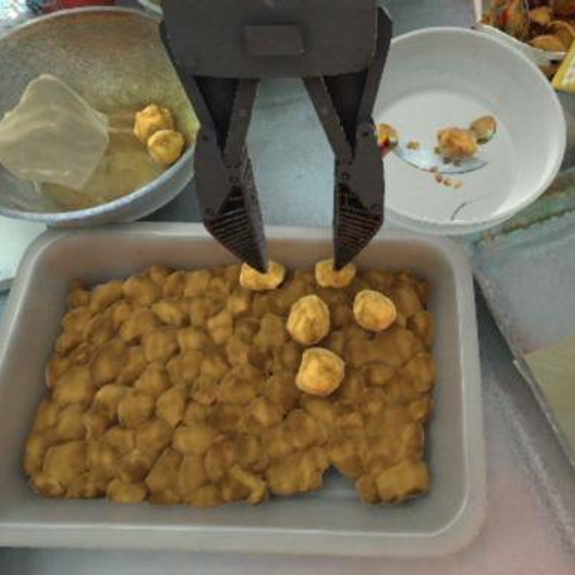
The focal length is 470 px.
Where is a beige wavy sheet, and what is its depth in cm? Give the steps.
Location: (47, 120)
Endpoints: (13, 109), (94, 170)
Apparent size = √((94 − 13)² + (170 − 109)²) = 101 px
True size ≈ 7.1 cm
Depth = focal length × true size ÷ apparent size = 470 × 7.1 ÷ 101 = 33.0 cm
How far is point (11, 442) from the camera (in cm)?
29.4
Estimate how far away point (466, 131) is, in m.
0.355
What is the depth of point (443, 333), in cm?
32.0
